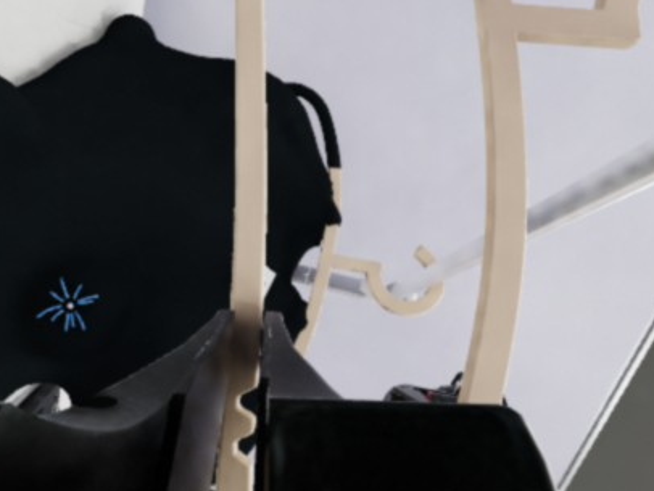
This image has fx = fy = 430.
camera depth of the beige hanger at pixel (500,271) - 6in
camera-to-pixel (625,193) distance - 8in
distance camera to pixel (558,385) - 31in
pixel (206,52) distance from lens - 24in
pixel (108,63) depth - 16in
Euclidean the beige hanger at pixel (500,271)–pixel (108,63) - 17in
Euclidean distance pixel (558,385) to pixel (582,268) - 9in
